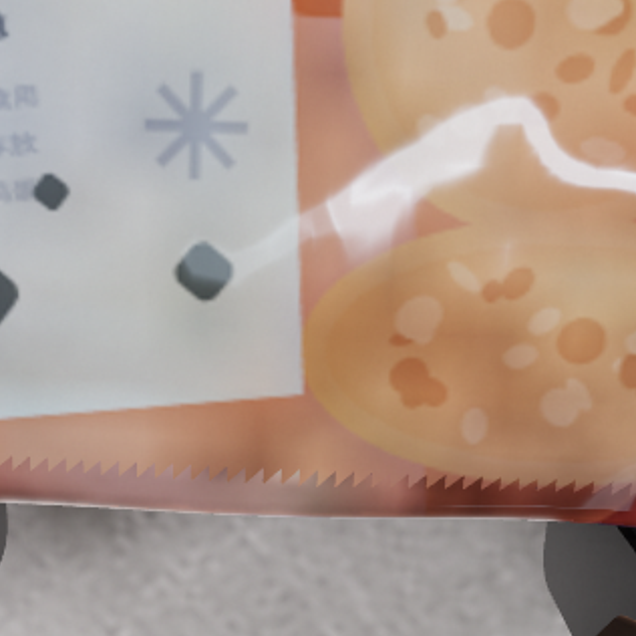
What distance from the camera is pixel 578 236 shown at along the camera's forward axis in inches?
4.14

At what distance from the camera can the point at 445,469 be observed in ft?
0.365

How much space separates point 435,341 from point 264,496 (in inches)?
1.09

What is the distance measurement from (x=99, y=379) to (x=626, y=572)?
6.7cm

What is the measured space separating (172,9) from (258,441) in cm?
4.9

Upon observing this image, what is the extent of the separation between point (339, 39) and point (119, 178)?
0.091 feet

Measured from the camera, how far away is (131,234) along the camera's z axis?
0.104m

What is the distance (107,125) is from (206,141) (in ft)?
0.036

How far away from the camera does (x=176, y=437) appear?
109 millimetres

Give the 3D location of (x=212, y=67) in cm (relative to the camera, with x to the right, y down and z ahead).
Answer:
(-1.1, -2.7, 9.9)

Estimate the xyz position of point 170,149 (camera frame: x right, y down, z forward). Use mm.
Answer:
(-16, -18, 101)

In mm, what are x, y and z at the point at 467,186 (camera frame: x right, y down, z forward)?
(16, -14, 103)

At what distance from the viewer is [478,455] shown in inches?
4.37

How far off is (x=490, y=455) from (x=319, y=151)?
4.1 cm

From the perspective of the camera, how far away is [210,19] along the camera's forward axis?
98 mm

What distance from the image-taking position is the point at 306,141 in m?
0.101

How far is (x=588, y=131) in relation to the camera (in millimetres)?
102

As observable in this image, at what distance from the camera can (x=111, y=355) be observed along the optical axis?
10.7 centimetres
